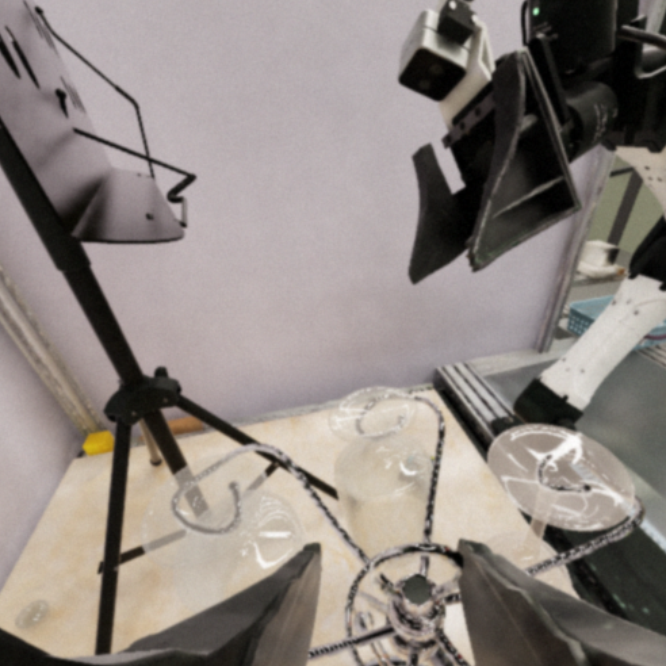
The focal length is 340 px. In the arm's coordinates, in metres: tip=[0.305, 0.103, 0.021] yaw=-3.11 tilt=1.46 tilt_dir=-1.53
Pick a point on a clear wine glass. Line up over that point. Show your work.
Clear wine glass: pixel (513, 448)
Spot straight below the gripper: (397, 581)
Error right in the image ≈ 0.068 m
Error up in the image ≈ 0.071 m
Image right, in the arm's axes = (cos(yaw), sin(yaw)) = (cos(-3.11), sin(-3.11)) = (-1.000, -0.032)
Image up, in the arm's axes = (-sin(yaw), cos(yaw)) = (0.032, -1.000)
Move = error right × image right + error up × image up = 0.068 × (-1.000, -0.032) + 0.071 × (0.032, -1.000) = (-0.066, -0.073) m
Goal = tip + move = (0.305, 0.103) + (-0.066, -0.073) = (0.239, 0.030) m
Distance to move = √((-0.066)² + (-0.073)²) = 0.098 m
Lined up already (within 0.02 m)? 0.098 ≥ 0.02, so no
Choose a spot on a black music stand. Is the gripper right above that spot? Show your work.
Black music stand: pixel (114, 201)
Spot straight below the gripper: (397, 581)
Error right in the image ≈ -0.162 m
Error up in the image ≈ 0.154 m
Image right, in the arm's axes = (cos(yaw), sin(yaw)) = (cos(-3.11), sin(-3.11)) = (-1.000, -0.032)
Image up, in the arm's axes = (-sin(yaw), cos(yaw)) = (0.032, -1.000)
Move = error right × image right + error up × image up = -0.162 × (-1.000, -0.032) + 0.154 × (0.032, -1.000) = (0.167, -0.149) m
Goal = tip + move = (0.305, 0.103) + (0.167, -0.149) = (0.472, -0.046) m
Distance to move = √(0.167² + (-0.149)²) = 0.224 m
Lined up (within 0.02 m)? 0.224 ≥ 0.02, so no
